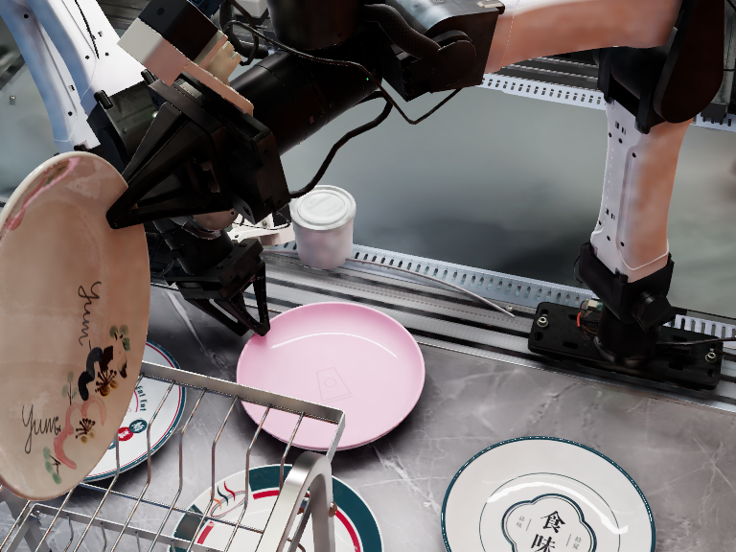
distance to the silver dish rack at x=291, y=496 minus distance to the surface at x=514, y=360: -0.60 meters
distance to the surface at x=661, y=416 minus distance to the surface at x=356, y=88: 0.41 meters
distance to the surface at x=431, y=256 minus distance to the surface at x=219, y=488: 0.26 meters
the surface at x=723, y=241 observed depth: 1.33 meters
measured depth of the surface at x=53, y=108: 1.19 meters
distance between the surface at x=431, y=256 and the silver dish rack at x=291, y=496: 0.74 meters
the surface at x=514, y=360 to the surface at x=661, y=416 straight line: 0.17 meters
